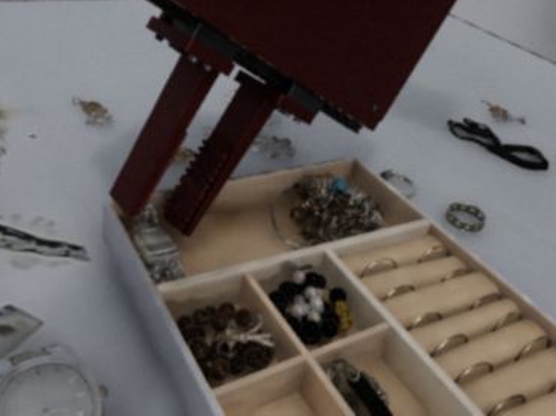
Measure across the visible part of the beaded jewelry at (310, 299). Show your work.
True span ≈ 3.0 cm
Opposite edges: (293, 277), (337, 335)
Apparent span = √((337 − 293)² + (335 − 277)²) = 73 px
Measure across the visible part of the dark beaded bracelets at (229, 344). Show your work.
True span ≈ 2.6 cm
Opposite edges: (218, 311), (239, 374)
Apparent span = √((239 − 218)² + (374 − 311)²) = 66 px
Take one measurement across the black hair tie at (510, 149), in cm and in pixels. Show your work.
True span ≈ 7.9 cm
Opposite edges: (448, 121), (548, 166)
Apparent span = √((548 − 448)² + (166 − 121)²) = 110 px
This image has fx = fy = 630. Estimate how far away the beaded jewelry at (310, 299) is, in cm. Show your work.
Depth = focal length × true span ÷ apparent span = 630 × 3.0 ÷ 73 = 25.9 cm
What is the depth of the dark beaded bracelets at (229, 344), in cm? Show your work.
Depth = focal length × true span ÷ apparent span = 630 × 2.6 ÷ 66 = 24.8 cm
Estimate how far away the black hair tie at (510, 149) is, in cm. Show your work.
Depth = focal length × true span ÷ apparent span = 630 × 7.9 ÷ 110 = 45.2 cm
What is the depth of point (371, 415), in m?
0.234
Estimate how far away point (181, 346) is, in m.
0.227
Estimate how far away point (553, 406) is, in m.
0.231
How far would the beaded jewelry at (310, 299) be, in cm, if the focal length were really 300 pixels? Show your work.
Depth = focal length × true span ÷ apparent span = 300 × 3.0 ÷ 73 = 12.3 cm
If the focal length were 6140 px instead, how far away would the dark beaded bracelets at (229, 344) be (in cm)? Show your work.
Depth = focal length × true span ÷ apparent span = 6140 × 2.6 ÷ 66 = 241.9 cm
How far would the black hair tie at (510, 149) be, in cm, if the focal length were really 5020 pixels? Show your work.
Depth = focal length × true span ÷ apparent span = 5020 × 7.9 ÷ 110 = 360.5 cm
